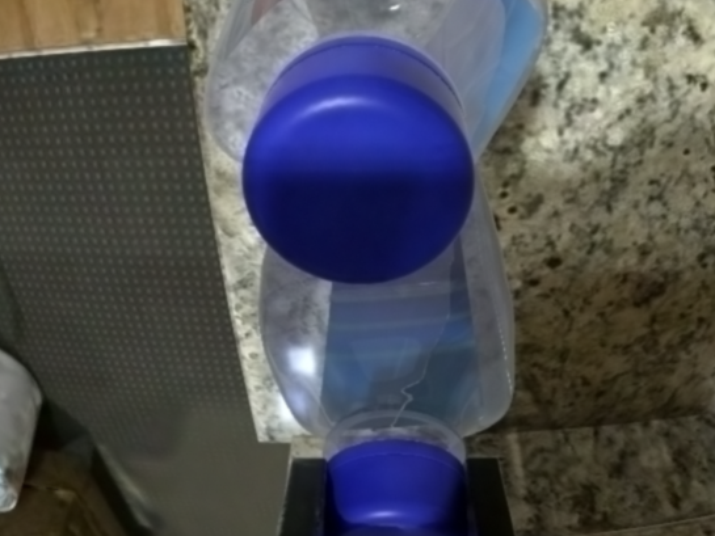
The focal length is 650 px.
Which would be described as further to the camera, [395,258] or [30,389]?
[30,389]

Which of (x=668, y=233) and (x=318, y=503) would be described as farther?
(x=668, y=233)

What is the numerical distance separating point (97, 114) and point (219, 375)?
730 mm

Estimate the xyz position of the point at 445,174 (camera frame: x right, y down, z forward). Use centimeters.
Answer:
(1.1, -1.1, 7.7)

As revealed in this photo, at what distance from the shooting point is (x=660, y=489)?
1.117ft

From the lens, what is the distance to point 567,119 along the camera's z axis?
0.857 feet

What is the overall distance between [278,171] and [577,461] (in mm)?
345

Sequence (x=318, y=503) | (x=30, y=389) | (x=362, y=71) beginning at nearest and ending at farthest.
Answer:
(x=362, y=71), (x=318, y=503), (x=30, y=389)

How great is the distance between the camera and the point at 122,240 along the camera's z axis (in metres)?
1.371

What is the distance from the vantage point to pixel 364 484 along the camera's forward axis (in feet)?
0.397

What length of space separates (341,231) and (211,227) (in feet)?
4.247

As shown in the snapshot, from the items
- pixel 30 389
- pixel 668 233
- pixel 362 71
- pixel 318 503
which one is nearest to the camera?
pixel 362 71

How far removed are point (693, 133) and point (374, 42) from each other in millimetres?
236

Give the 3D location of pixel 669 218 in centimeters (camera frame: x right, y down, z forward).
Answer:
(15.2, -2.1, 29.0)

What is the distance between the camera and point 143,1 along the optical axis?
1.048 m

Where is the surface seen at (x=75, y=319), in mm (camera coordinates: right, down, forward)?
(-707, 144, 1529)

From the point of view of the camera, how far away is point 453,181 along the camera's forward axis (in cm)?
7.7

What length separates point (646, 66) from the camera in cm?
24.4

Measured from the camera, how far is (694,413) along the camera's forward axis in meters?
0.381

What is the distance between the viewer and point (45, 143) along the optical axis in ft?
4.040

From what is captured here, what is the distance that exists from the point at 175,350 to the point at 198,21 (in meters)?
1.418
